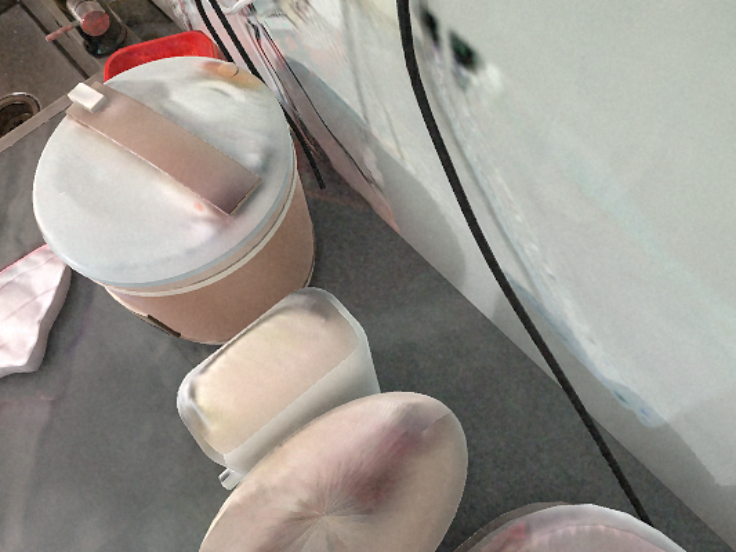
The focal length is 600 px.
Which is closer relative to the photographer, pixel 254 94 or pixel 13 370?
pixel 254 94

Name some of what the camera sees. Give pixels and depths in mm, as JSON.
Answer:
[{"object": "black cord", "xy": [236, 44], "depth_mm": 606}, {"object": "white towel", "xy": [0, 342], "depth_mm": 656}]

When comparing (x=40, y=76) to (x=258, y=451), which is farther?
(x=40, y=76)

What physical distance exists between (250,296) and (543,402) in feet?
1.023

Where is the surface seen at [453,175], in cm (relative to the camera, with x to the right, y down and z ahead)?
(6.3, -7.3, 44.1)

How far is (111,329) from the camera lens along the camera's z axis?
2.235 feet

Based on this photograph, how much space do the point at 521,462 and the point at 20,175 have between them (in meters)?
0.722

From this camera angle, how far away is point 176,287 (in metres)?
0.490

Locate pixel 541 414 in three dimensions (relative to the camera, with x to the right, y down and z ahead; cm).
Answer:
(17.4, 13.9, 60.5)

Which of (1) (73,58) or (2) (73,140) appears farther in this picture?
(1) (73,58)

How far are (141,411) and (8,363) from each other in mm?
158

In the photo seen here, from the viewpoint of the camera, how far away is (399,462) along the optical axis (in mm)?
388

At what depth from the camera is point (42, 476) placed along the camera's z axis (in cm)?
61.8

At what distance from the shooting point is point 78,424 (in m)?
0.638

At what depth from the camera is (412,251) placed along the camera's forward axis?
69.1 cm

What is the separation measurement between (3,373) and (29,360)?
0.046 meters

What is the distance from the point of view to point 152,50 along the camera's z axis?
2.611ft

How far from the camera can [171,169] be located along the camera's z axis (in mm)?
481
